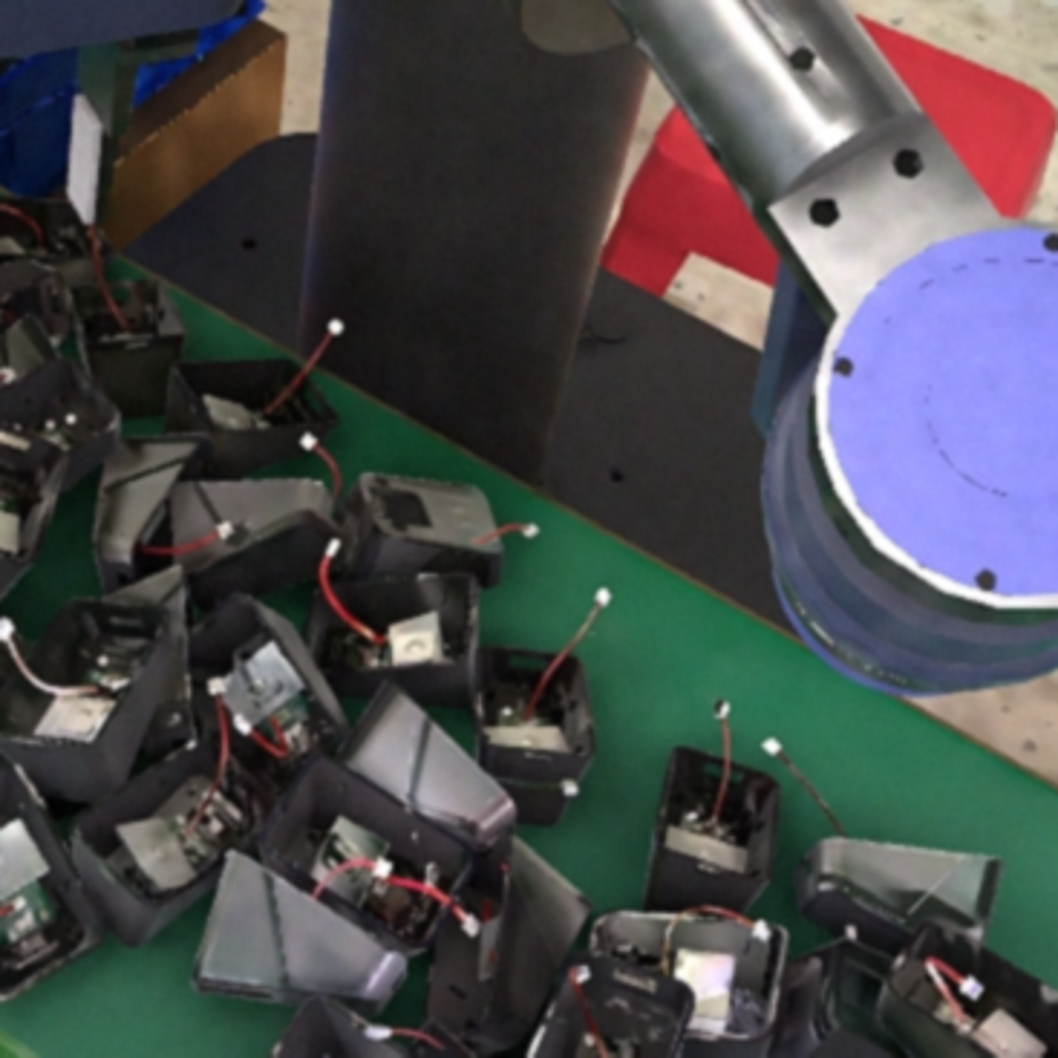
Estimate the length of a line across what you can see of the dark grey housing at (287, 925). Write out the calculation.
True size ≈ 5.4 cm
Edge pixels: (211, 915), (383, 939)
Apparent size = √((383 - 211)² + (939 - 915)²) = 174 px
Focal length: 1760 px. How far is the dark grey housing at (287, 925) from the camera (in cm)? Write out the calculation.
Depth = focal length × true size / apparent size = 1760 × 5.4 / 174 = 54.6 cm
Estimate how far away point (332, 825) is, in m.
0.60
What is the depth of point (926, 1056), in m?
0.55
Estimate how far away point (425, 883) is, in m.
0.59
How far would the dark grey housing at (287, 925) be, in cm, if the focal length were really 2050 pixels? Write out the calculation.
Depth = focal length × true size / apparent size = 2050 × 5.4 / 174 = 63.6 cm
